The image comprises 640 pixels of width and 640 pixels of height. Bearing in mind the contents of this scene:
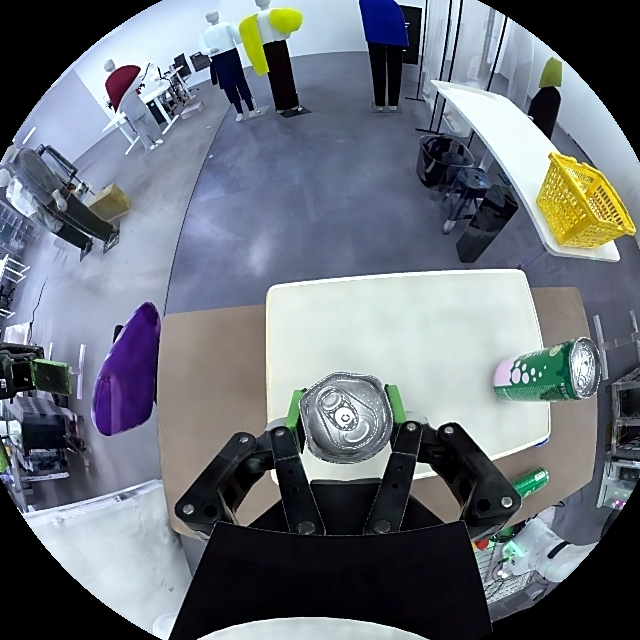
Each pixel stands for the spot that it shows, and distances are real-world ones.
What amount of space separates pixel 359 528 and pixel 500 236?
6.759 feet

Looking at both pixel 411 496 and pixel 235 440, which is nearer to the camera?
pixel 411 496

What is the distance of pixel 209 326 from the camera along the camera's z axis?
0.533m

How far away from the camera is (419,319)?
271 millimetres

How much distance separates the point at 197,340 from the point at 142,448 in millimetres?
1580

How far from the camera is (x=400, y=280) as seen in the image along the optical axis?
0.287 m

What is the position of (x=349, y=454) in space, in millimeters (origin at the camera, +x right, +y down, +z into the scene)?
(16, 72, 118)

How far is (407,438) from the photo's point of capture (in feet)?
0.331

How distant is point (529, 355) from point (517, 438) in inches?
4.93

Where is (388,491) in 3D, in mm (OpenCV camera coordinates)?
(25, 62, 72)

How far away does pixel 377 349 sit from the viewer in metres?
0.268

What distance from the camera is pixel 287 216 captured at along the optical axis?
5.480ft

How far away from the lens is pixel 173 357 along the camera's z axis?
1.717ft

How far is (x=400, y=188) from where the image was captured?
1.641 m

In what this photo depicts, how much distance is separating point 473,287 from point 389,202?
1.598 m

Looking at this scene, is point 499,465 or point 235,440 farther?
point 499,465

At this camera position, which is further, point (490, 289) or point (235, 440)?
point (490, 289)
